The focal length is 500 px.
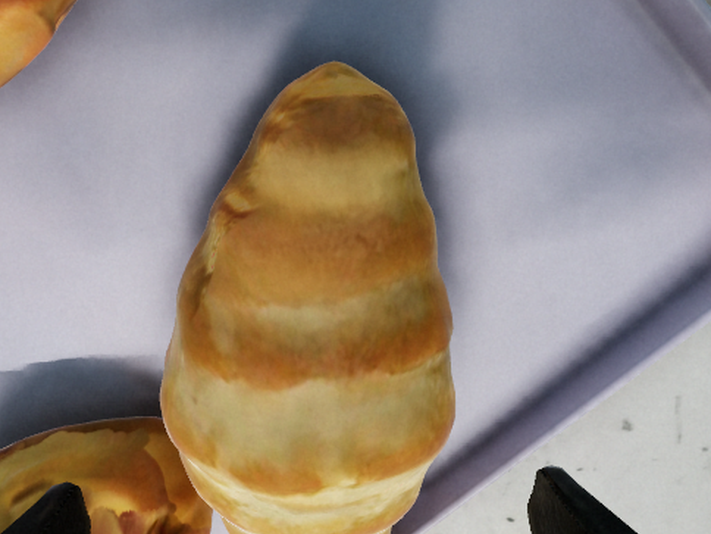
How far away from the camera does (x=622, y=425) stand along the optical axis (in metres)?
0.161

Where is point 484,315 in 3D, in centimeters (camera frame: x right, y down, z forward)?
(3.4, 1.3, 14.0)

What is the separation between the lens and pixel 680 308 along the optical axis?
13.6 cm

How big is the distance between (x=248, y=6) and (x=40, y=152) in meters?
0.061

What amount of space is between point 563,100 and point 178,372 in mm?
107

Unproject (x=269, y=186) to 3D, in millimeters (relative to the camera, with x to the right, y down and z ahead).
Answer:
(-17, -16, 97)

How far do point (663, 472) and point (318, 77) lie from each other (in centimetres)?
16.4

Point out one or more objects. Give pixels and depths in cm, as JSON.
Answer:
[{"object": "striped golden croissant", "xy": [316, 437], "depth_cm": 9.6}]

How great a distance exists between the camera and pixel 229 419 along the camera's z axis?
0.098m

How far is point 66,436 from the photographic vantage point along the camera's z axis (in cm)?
13.1

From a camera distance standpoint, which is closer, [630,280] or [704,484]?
[630,280]

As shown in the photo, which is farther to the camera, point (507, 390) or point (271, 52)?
point (507, 390)

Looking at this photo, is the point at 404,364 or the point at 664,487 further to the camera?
the point at 664,487

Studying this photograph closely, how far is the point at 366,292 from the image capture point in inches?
3.80

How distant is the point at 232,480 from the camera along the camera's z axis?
0.100 meters

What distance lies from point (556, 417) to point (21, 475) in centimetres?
14.2

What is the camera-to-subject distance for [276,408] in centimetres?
9.6

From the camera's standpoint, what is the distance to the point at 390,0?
10.9 centimetres
